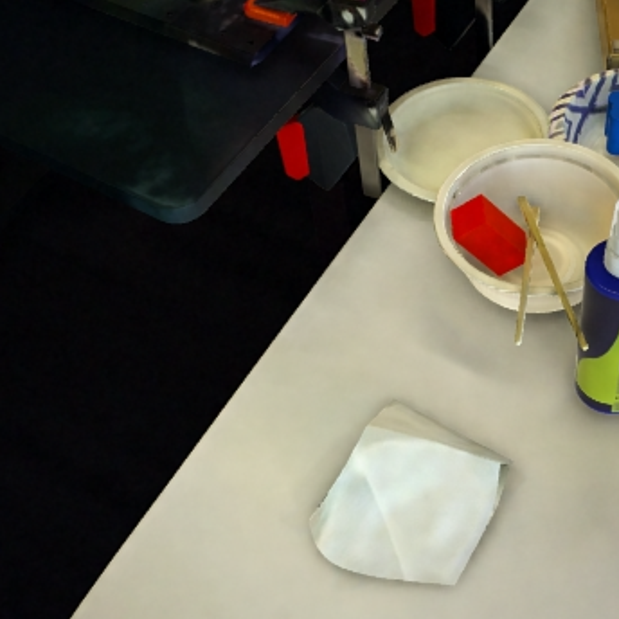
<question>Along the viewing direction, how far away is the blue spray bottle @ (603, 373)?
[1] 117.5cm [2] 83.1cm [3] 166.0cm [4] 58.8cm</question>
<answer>2</answer>
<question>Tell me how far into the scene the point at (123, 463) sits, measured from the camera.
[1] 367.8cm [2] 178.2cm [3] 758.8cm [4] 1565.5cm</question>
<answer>2</answer>
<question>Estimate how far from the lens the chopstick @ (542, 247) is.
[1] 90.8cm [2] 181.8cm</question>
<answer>1</answer>
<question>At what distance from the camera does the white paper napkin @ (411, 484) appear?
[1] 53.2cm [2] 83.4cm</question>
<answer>2</answer>
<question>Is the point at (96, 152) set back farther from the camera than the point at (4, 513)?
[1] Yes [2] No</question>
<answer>2</answer>
